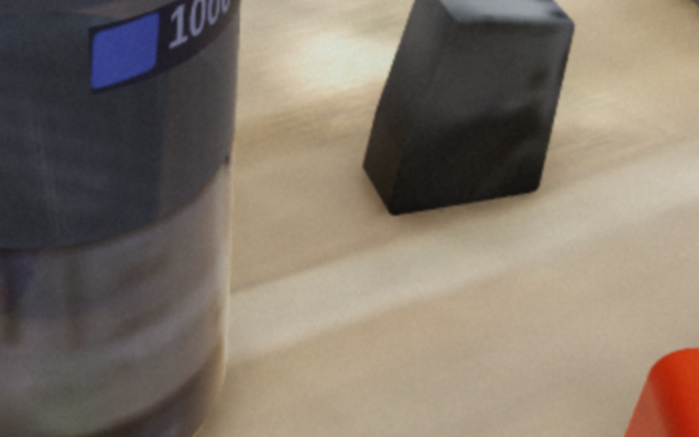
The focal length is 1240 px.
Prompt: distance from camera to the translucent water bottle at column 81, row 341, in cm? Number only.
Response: 26.5

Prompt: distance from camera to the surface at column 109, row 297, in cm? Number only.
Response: 26.0

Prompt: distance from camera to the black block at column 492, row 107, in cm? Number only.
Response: 38.3

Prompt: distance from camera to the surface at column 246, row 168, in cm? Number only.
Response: 41.3

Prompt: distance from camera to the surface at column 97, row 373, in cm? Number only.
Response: 27.3

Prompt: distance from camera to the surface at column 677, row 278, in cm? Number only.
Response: 39.0

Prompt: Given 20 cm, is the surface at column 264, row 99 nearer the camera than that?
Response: Nope.

